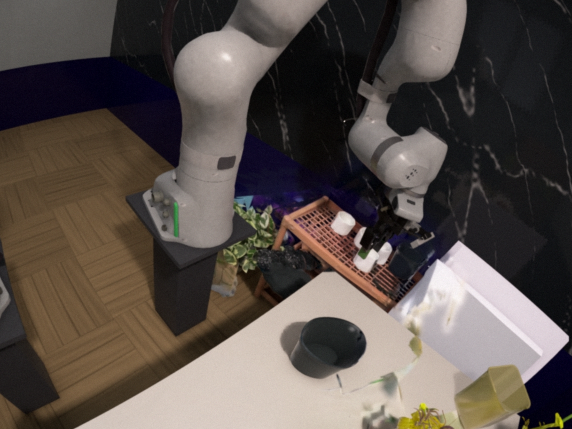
**Estimate how far from the lens the white board seen at <499, 291> is.
[A] 1.306 metres
[B] 0.519 metres
[C] 0.823 metres**
[B] 0.519 metres

**Could you estimate how far the artificial yellow flowers seen at <407, 425> is from the camera?
[A] 0.298 metres
[B] 0.649 metres**
[A] 0.298 metres

**Estimate the distance that separates the small white pot seen at <342, 227> and the black plastic pot seen at <341, 343>.
[A] 0.230 metres
[B] 0.460 metres**
[B] 0.460 metres

